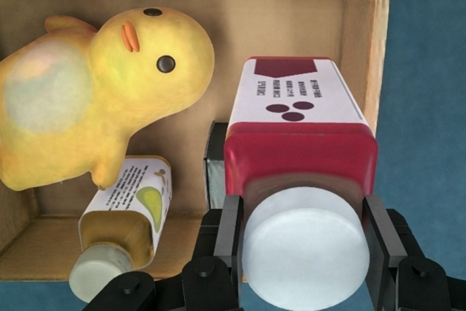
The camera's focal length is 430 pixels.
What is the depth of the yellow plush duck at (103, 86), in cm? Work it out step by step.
True span ≈ 13.6 cm
Endpoints: (103, 24), (103, 190)
Apparent span = 190 − 24 = 166 px
Depth = focal length × true span / apparent span = 430 × 13.6 / 166 = 35.2 cm
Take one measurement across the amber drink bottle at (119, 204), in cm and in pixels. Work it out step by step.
True span ≈ 7.1 cm
Endpoints: (93, 197), (165, 218)
Apparent span = √((165 − 93)² + (218 − 197)²) = 75 px
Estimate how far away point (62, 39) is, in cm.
35.1
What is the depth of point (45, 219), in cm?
48.3
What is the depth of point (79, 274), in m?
0.31
